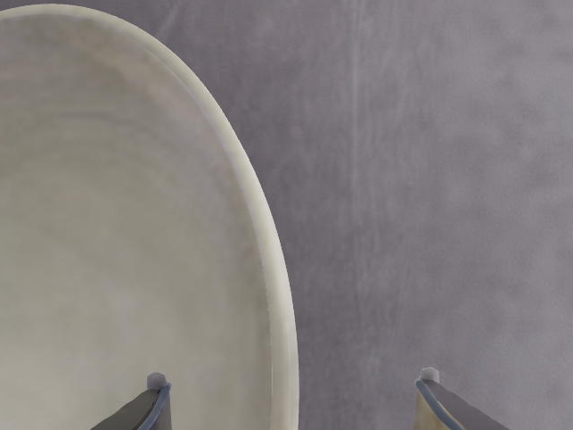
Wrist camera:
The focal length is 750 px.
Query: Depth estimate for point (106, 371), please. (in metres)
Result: 0.181 m.
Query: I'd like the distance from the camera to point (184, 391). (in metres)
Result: 0.167 m.
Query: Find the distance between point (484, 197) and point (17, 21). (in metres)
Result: 0.293 m.
